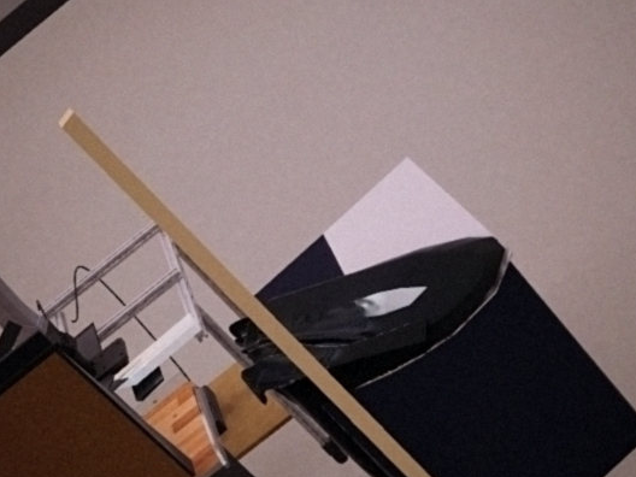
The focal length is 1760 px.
1. The surface at [10, 318] from the black jacket @ [349, 311], distance? (in m) Digits only.
0.63
2. Tell me the distance between the surface at [630, 407] and the surface at [513, 374]. (in m) Digits only.
0.26
3. Let me check the distance from the surface at [446, 284] to the surface at [3, 360]. (in m) Digits only.
0.73
4. If I'm looking through this camera, how far away is the black jacket @ [349, 311]? (in m) Digits only.
2.96
5. Work out how far the surface at [630, 407] is from the camera's viewpoint. (in m) Digits only.
3.11
6. Estimate depth: the surface at [10, 318]. (in m) Digits only.
3.14
